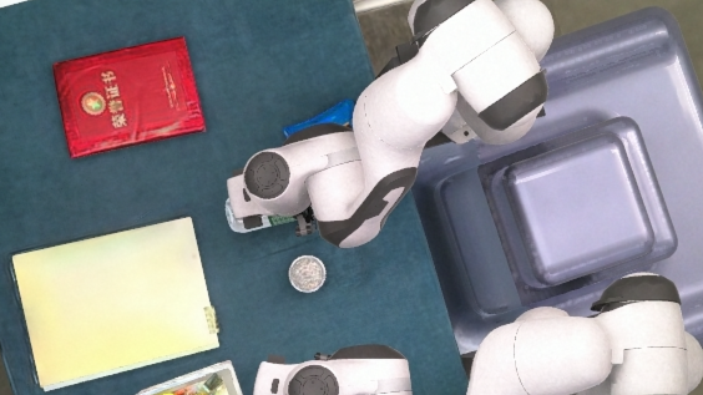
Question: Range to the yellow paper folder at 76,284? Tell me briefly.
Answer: Approximately 4.04 m.

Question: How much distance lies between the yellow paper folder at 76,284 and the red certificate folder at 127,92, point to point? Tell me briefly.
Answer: 0.32 m or so.

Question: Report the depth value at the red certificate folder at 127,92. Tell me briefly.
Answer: Estimated at 4.06 m.

